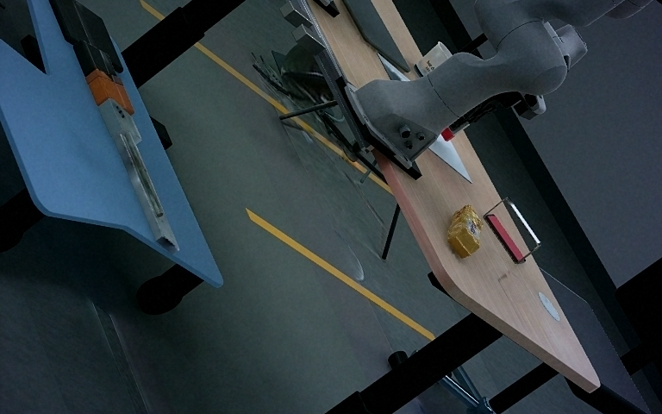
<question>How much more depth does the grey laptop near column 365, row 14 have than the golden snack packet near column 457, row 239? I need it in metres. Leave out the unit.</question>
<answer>0.67</answer>
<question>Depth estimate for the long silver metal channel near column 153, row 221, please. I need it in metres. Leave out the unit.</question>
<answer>4.56</answer>
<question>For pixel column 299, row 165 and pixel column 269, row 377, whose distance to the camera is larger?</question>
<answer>pixel column 299, row 165</answer>
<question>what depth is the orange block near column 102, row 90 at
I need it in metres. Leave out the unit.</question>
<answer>4.77</answer>
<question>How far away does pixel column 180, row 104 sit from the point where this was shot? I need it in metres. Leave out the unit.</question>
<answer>5.93</answer>
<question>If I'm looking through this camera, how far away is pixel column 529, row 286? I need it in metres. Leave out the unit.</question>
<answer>4.72</answer>
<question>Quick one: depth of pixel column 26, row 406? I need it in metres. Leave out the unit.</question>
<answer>3.99</answer>
